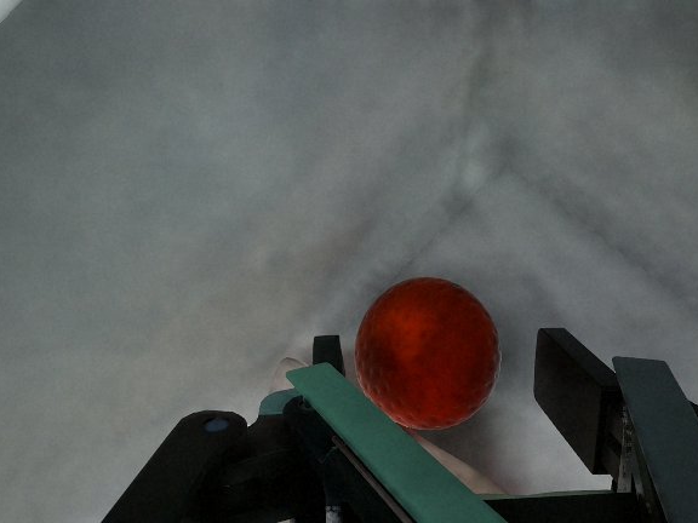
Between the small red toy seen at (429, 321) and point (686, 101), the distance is 7.9 cm.
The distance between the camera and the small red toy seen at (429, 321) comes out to 16.5 cm.
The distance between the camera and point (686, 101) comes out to 13.4 cm.
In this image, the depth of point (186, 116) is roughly 11.2 cm.
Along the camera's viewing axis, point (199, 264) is 14.4 cm out.
